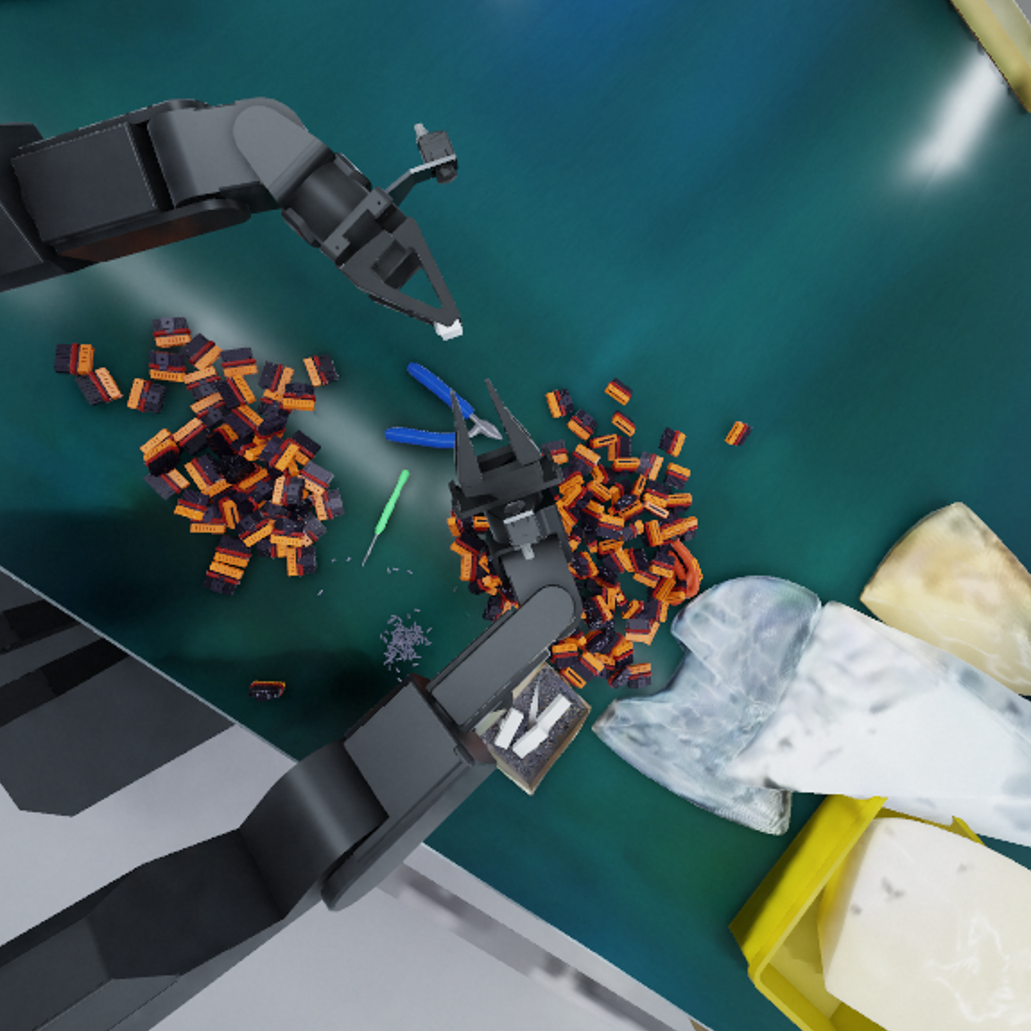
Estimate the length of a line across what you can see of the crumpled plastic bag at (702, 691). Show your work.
True size ≈ 32.1 cm
Edges: (686, 799), (719, 582)
Apparent size = √((719 − 686)² + (799 − 582)²) = 219 px
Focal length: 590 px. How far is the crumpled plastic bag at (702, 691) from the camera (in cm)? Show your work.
Depth = focal length × true size ÷ apparent size = 590 × 32.1 ÷ 219 = 86.5 cm
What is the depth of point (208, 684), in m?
0.694
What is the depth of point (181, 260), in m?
0.688
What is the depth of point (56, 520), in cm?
65.2
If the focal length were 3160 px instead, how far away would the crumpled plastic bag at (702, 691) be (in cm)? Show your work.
Depth = focal length × true size ÷ apparent size = 3160 × 32.1 ÷ 219 = 463.2 cm
